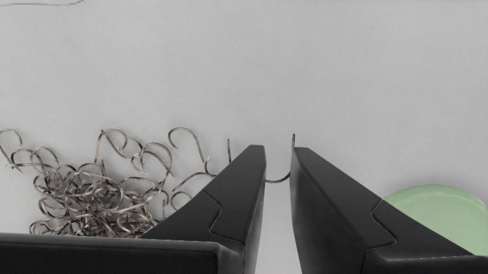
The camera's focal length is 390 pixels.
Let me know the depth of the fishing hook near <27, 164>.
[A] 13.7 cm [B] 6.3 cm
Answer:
A
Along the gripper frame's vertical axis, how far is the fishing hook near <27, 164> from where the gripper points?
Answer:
down 1.5 cm
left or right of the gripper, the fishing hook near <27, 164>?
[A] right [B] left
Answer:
B
